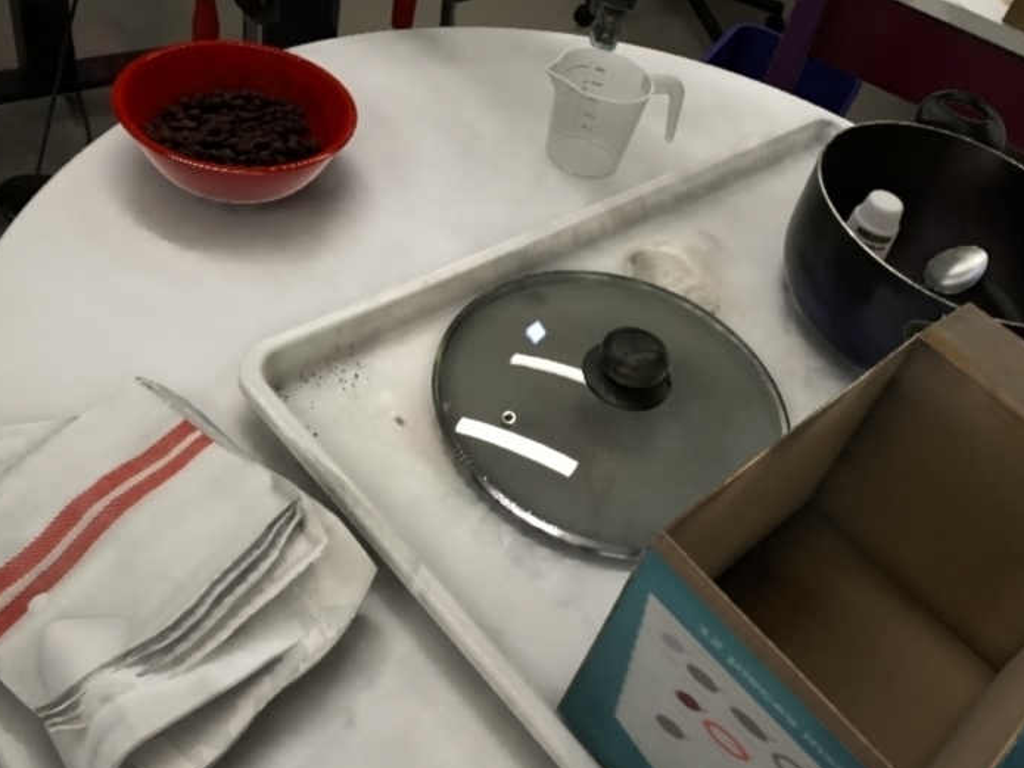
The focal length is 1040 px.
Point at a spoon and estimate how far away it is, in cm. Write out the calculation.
Position in the image: (954, 270)
Opposite edges: (925, 269), (983, 269)
Span in pixels = 983 - 925 = 58 px
Real span ~ 5.0 cm
Depth = focal length * real span / span in pixels = 1040 * 5.0 / 58 = 89.7 cm
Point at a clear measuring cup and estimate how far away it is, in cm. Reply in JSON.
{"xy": [590, 134], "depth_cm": 85.6}
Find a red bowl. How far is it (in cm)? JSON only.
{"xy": [153, 86], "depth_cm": 76.1}
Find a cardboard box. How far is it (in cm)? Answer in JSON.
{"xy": [803, 653], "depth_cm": 60.2}
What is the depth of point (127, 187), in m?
0.734
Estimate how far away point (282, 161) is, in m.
0.755
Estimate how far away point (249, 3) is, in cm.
89.5
